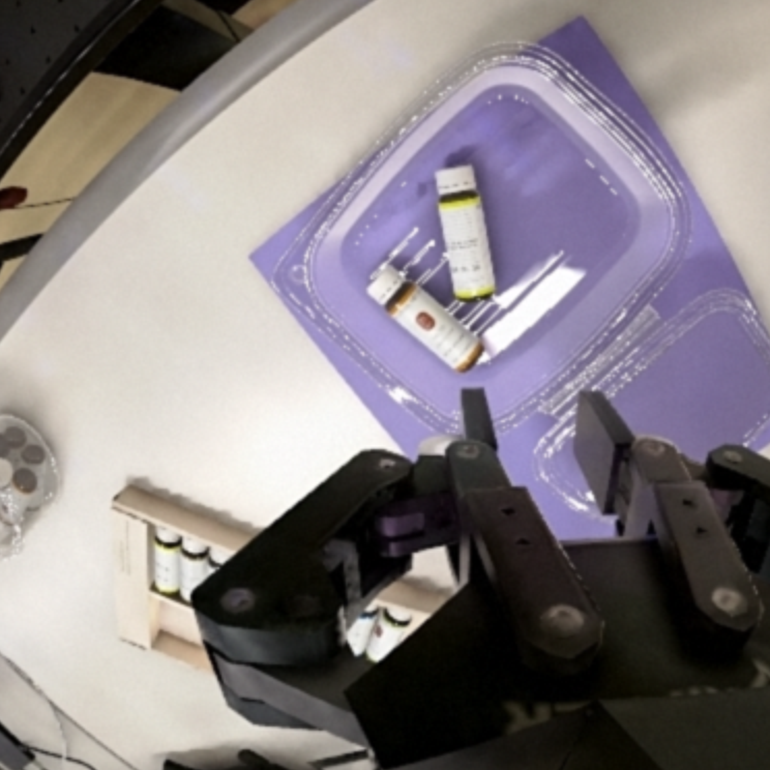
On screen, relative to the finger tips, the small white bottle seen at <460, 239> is higher.
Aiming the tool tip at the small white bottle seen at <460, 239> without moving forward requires 1.4 centimeters left and 3.5 centimeters up.
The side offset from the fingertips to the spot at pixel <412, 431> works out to 4.5 centimeters left.
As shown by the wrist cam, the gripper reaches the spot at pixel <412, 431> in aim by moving down.
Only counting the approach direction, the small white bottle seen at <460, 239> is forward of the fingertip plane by 16.0 centimeters.
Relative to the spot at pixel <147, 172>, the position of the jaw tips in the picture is lower.
